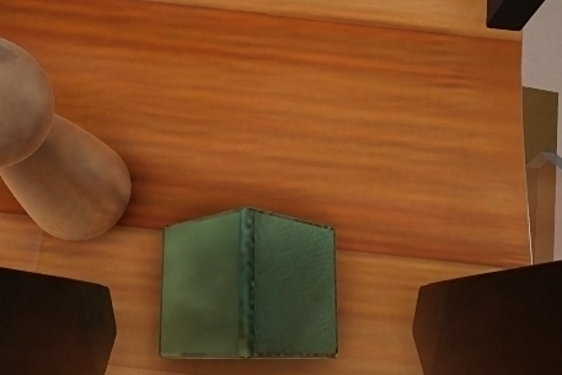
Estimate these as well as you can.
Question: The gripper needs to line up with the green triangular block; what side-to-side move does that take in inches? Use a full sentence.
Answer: Centering the tool tip on the green triangular block calls for a sideways translation of 0.3 inches to the left.

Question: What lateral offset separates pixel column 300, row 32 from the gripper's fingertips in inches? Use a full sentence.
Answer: The left/right gap between the gripper fingers and pixel column 300, row 32 measures 0.4 inches to the right.

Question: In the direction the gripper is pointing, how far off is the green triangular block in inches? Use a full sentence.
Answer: The fingertips would draw level with the green triangular block after a forward move of 0.2 inches.

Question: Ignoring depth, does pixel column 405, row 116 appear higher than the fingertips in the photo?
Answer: Yes.

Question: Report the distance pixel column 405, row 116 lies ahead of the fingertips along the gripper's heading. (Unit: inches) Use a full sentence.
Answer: Ignoring sideways offset, pixel column 405, row 116 is ahead of the fingertips along the gripper's pointing direction by 2.0 inches.

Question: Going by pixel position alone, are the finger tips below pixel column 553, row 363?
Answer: No.

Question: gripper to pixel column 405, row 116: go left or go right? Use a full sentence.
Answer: With respect to the fingers, pixel column 405, row 116 is located on the right.

